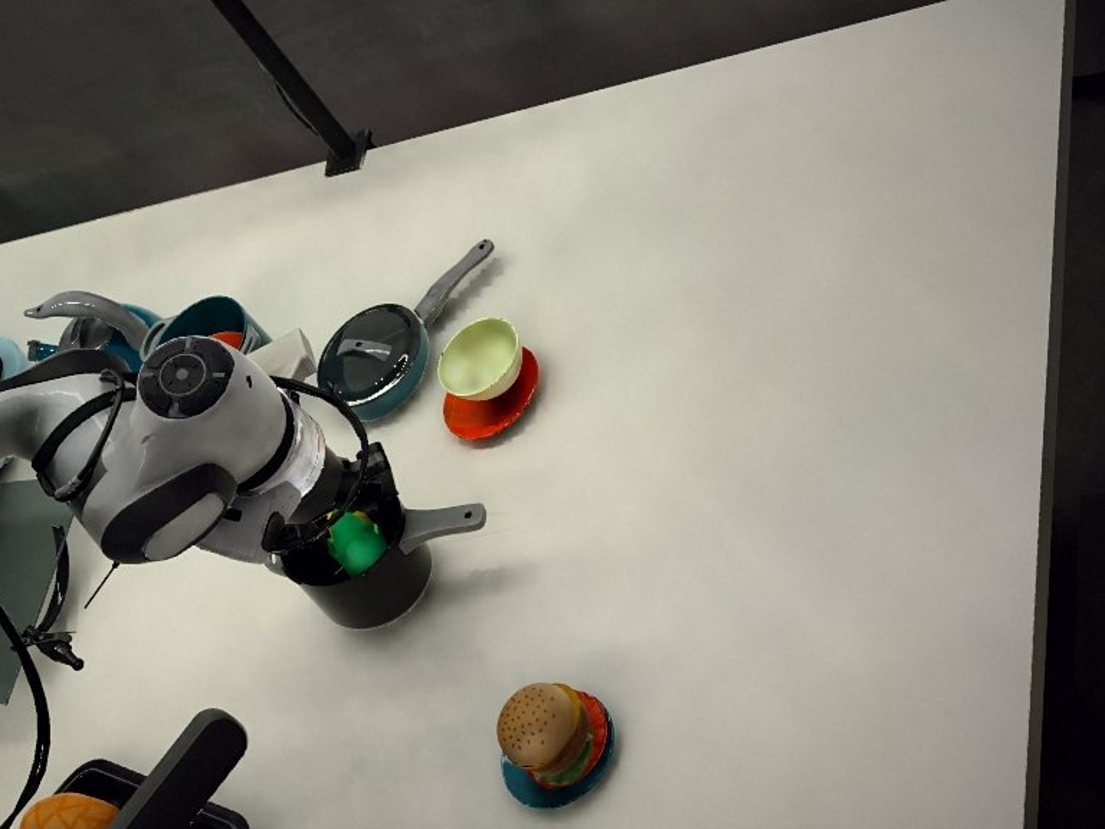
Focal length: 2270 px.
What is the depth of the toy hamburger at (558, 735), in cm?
172.4
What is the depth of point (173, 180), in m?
3.10
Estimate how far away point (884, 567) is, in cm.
169.8
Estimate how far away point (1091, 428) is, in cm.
257.9
